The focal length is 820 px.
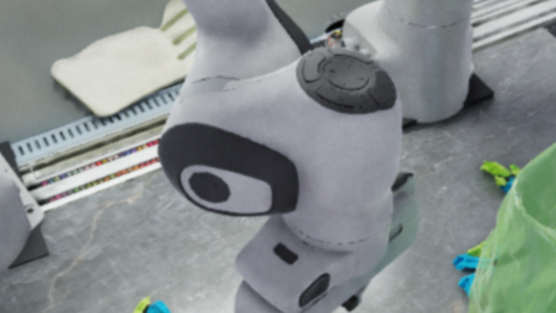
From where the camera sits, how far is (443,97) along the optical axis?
3.467 ft

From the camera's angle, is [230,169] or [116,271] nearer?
[230,169]

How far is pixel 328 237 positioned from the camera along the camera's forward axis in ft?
2.04

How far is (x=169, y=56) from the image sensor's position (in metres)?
1.16

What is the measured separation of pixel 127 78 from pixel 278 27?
511 millimetres

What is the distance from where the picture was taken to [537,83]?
113.5cm

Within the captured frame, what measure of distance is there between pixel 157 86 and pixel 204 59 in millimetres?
486

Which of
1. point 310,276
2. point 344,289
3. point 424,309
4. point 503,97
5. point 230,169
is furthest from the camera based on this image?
point 503,97

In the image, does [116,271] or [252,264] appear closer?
[252,264]

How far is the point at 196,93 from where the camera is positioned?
0.61 m

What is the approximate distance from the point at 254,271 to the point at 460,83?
0.53 metres

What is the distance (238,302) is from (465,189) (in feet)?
1.40

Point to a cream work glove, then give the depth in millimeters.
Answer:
(157, 55), 1160 millimeters

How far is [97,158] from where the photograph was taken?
40.88 inches

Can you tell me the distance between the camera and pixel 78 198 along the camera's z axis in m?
0.99

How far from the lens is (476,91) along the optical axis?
110.5 cm

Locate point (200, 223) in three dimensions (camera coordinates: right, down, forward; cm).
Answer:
(-9.0, 7.8, 95.7)

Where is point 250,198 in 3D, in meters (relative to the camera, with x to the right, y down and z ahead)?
(-0.020, 0.030, 0.593)
